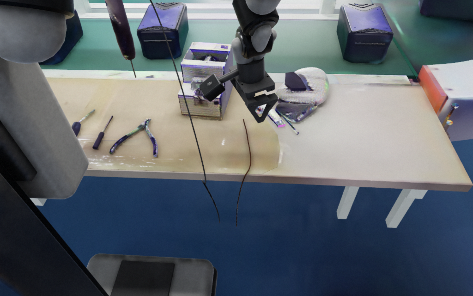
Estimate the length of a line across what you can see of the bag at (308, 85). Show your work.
True size ≈ 13.8 cm
Opposite edges: (281, 84), (328, 86)
Apparent size = √((328 − 281)² + (86 − 84)²) = 47 px
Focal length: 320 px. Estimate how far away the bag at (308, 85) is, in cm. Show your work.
Depth = focal length × true size / apparent size = 320 × 13.8 / 47 = 94.0 cm
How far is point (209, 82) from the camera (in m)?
0.660
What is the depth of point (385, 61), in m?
1.078
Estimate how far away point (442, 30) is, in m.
1.216
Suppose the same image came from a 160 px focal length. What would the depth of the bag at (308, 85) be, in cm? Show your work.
Depth = focal length × true size / apparent size = 160 × 13.8 / 47 = 47.0 cm
